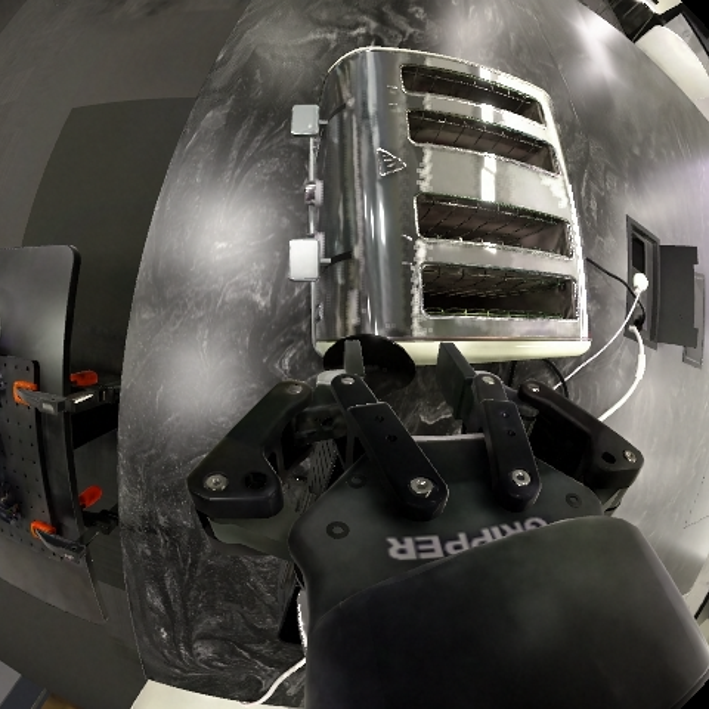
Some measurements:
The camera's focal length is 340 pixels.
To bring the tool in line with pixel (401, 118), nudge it right.
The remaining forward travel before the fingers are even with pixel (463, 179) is 84 mm.
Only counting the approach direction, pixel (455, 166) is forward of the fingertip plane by 88 mm.
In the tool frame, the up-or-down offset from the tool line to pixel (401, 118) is 139 mm up.
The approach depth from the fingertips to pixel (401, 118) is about 101 mm.
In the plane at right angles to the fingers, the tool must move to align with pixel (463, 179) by 58 mm to the right and 96 mm up.
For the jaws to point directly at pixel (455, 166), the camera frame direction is up.
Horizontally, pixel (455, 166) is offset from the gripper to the right.
